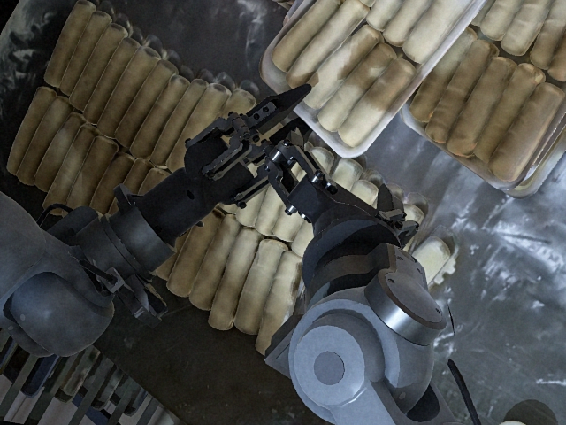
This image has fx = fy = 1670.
For this image, determine the depth of point (208, 405).
A: 1.60 meters
B: 0.84 meters
C: 0.23 meters
D: 0.44 meters
Answer: A
Is point (332, 403) more remote from the camera than point (439, 15)?
A: No
B: Yes
Answer: A
Estimate depth: point (126, 403).
A: 3.84 meters
B: 2.40 meters
C: 1.50 meters
D: 0.94 meters
Answer: B
